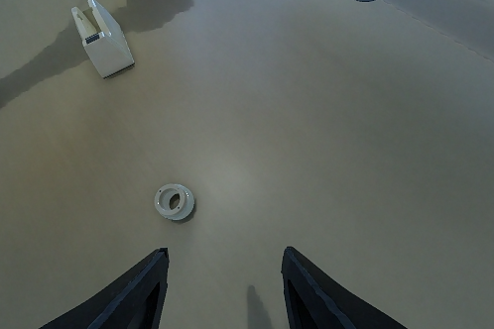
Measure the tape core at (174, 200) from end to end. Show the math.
Physical span ~ 4.0 cm
Opposite edges: (154, 200), (187, 200)
Span in the image = 187 - 154 = 33 px
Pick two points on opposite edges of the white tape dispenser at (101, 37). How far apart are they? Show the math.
Physical span ~ 11.7 cm
Opposite edges: (87, 9), (118, 71)
Span in the image = sqrt((118 - 87)**2 + (71 - 9)**2) = 69 px
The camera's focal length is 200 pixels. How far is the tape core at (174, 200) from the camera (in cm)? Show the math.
Depth = focal length * physical span / span in the image = 200 * 4.0 / 33 = 24.2 cm
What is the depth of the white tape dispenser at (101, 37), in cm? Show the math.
Depth = focal length * physical span / span in the image = 200 * 11.7 / 69 = 33.9 cm
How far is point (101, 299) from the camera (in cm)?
5.5
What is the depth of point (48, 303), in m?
0.25
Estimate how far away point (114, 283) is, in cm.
6.3
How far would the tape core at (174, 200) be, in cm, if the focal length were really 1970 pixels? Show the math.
Depth = focal length * physical span / span in the image = 1970 * 4.0 / 33 = 238.8 cm
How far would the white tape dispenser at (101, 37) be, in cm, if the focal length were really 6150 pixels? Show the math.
Depth = focal length * physical span / span in the image = 6150 * 11.7 / 69 = 1042.8 cm
